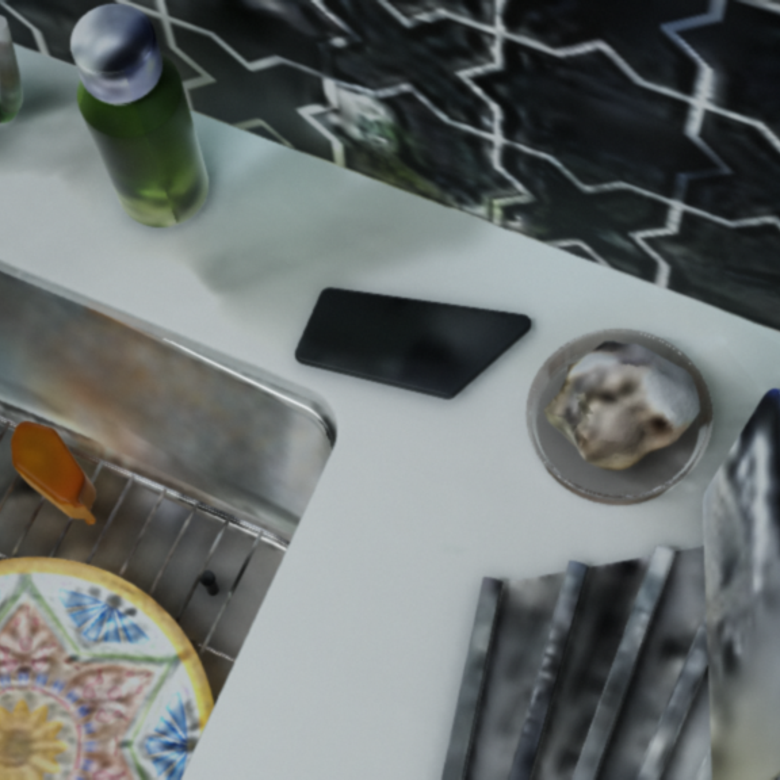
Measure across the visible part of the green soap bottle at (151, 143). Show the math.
Real size ~ 5.9 cm
Endpoints: (101, 161), (194, 129)
Size in the image = sqrt((194 - 101)**2 + (161 - 129)**2) = 98 px
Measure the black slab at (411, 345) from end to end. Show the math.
Real size ~ 11.9 cm
Endpoints: (303, 330), (498, 358)
Size in the image = sqrt((498 - 303)**2 + (358 - 330)**2) = 197 px
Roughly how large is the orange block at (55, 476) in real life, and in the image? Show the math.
Real size ~ 8.8 cm
Endpoints: (17, 425), (91, 524)
Size in the image = sqrt((91 - 17)**2 + (524 - 425)**2) = 124 px
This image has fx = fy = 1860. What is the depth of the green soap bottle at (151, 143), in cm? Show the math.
Depth = focal length * real size / size in the image = 1860 * 5.9 / 98 = 112.0 cm
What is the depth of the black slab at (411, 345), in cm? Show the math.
Depth = focal length * real size / size in the image = 1860 * 11.9 / 197 = 112.4 cm
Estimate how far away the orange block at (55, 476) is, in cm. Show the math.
Depth = focal length * real size / size in the image = 1860 * 8.8 / 124 = 132.0 cm
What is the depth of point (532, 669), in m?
1.046
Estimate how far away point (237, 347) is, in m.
1.141
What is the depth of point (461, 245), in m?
1.157
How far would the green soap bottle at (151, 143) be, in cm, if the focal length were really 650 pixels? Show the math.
Depth = focal length * real size / size in the image = 650 * 5.9 / 98 = 39.1 cm
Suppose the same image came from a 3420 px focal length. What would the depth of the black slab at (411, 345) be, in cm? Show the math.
Depth = focal length * real size / size in the image = 3420 * 11.9 / 197 = 206.6 cm
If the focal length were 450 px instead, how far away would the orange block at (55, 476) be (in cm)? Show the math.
Depth = focal length * real size / size in the image = 450 * 8.8 / 124 = 31.9 cm
